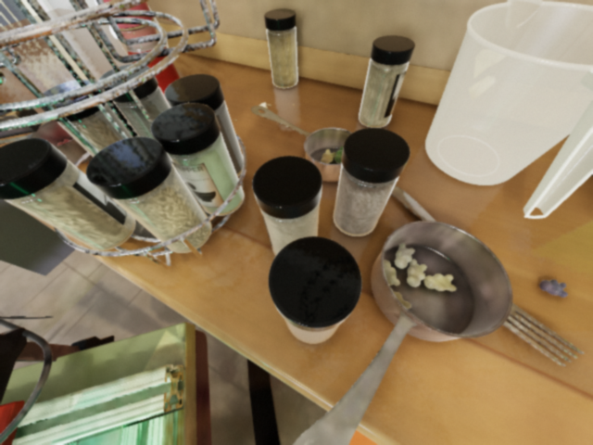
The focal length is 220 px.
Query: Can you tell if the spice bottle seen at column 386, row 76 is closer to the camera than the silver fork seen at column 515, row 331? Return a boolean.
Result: false
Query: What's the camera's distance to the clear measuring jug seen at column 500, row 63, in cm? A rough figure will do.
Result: 16 cm
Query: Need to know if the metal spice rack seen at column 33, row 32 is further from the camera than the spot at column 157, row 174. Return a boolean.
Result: false
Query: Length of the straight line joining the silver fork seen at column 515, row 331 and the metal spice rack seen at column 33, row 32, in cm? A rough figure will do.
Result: 29 cm
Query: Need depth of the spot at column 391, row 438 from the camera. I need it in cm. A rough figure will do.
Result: 14 cm
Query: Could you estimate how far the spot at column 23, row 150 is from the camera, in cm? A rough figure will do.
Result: 15 cm
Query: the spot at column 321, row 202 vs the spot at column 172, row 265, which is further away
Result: the spot at column 321, row 202
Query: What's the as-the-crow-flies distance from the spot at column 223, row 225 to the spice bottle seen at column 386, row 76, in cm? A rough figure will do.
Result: 24 cm
